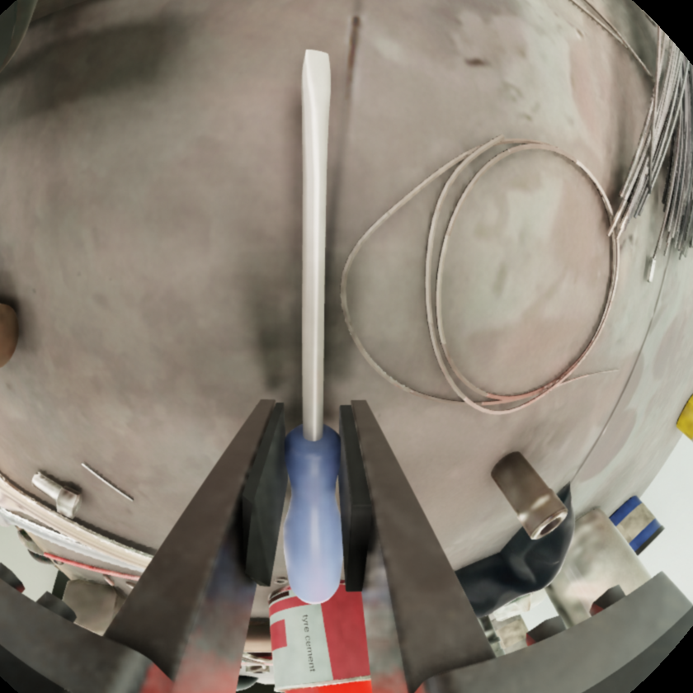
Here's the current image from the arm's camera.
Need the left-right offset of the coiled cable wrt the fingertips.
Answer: The horizontal offset in the image from the tool tip to the coiled cable is 7.1 centimeters right.
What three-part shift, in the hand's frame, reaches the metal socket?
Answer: To bring the fingertips to the metal socket, the gripper must move 9.6 centimeters right, 5.4 centimeters down and 0.9 centimeters forward.
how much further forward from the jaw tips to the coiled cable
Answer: The approach depth from the fingertips to the coiled cable is about 0.8 centimeters.
